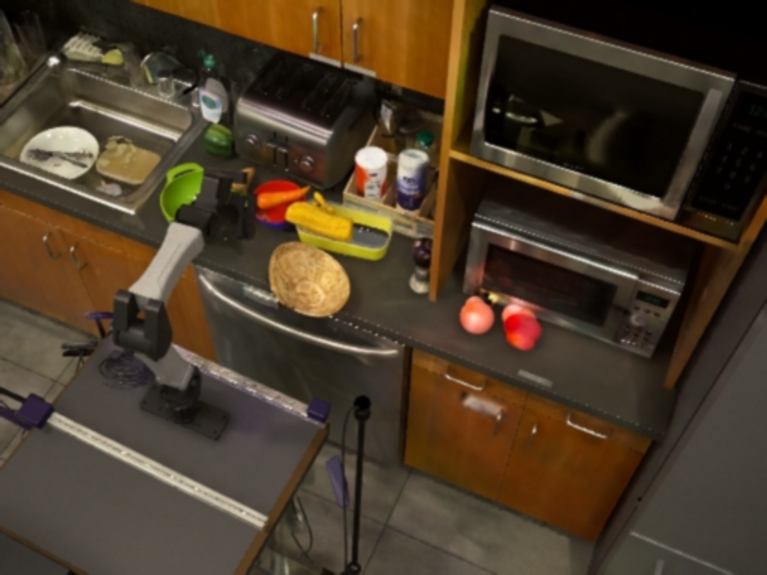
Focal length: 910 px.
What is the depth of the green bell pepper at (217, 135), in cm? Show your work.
Actual size ≈ 9.1 cm
Edges: (216, 122), (220, 156)
Size in the image = sqrt((220 - 216)^2 + (156 - 122)^2) = 34 px
Depth = focal length * actual size / size in the image = 910 * 9.1 / 34 = 243.6 cm
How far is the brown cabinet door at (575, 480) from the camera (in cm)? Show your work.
Actual size ≈ 29.5 cm
Edges: (510, 455), (618, 497)
Size in the image = sqrt((618 - 510)^2 + (497 - 455)^2) = 116 px
Depth = focal length * actual size / size in the image = 910 * 29.5 / 116 = 231.4 cm
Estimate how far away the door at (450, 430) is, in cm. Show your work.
Actual size ≈ 29.9 cm
Edges: (407, 414), (510, 454)
Size in the image = sqrt((510 - 407)^2 + (454 - 414)^2) = 110 px
Depth = focal length * actual size / size in the image = 910 * 29.9 / 110 = 247.4 cm
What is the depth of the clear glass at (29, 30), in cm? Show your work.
Actual size ≈ 13.0 cm
Edges: (23, 12), (38, 56)
Size in the image = sqrt((38 - 23)^2 + (56 - 12)^2) = 46 px
Depth = focal length * actual size / size in the image = 910 * 13.0 / 46 = 257.2 cm
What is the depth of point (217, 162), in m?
2.46
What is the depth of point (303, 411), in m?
2.00
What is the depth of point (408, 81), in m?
1.94
